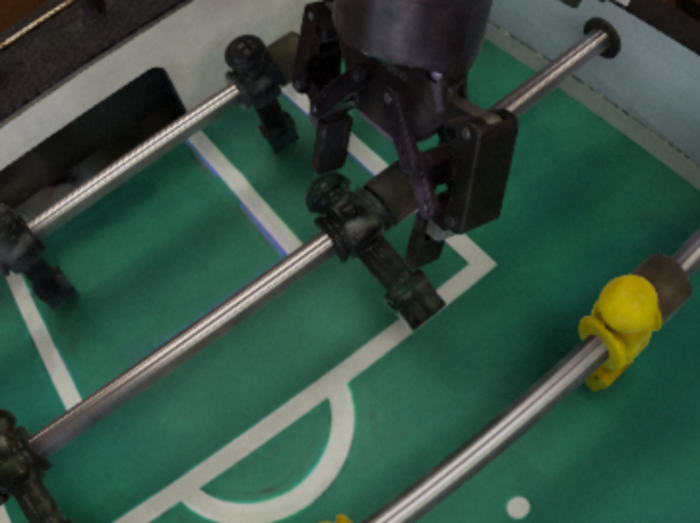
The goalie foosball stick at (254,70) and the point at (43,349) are 25.7 centimeters apart.
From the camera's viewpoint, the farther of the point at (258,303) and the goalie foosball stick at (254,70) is the goalie foosball stick at (254,70).
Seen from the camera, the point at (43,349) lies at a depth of 51.2 centimeters.
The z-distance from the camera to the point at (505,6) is 54.6 centimeters.
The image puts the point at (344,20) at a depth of 32.4 centimeters.
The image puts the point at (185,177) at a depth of 57.6 centimeters.
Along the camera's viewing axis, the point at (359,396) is 45.3 centimeters out.
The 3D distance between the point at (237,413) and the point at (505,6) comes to 36.3 centimeters.
